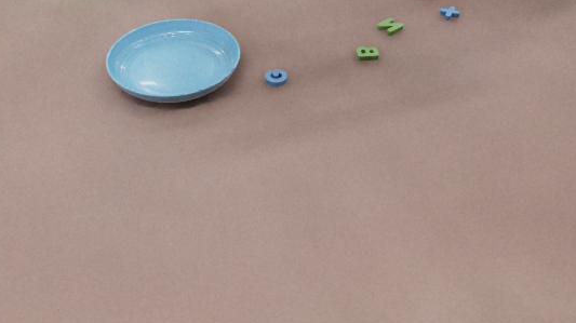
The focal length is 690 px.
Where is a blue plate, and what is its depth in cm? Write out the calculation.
Position in the image: (211, 52)
Edge pixels: (106, 61), (238, 61)
Span in the image = 238 - 106 = 132 px
Physical span ≈ 19.6 cm
Distance from the camera = focal length × physical span / span in the image = 690 × 19.6 / 132 = 102.5 cm
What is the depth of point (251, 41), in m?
1.074
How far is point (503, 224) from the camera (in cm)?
78.3
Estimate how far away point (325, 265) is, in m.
0.759
